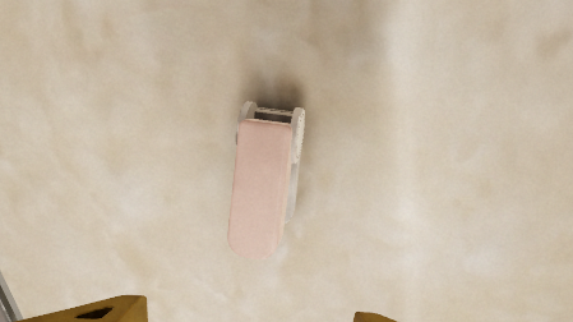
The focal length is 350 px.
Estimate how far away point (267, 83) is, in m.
0.17
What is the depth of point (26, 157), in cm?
21.4
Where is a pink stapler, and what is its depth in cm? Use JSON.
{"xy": [269, 206], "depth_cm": 15.0}
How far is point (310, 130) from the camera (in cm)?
17.5
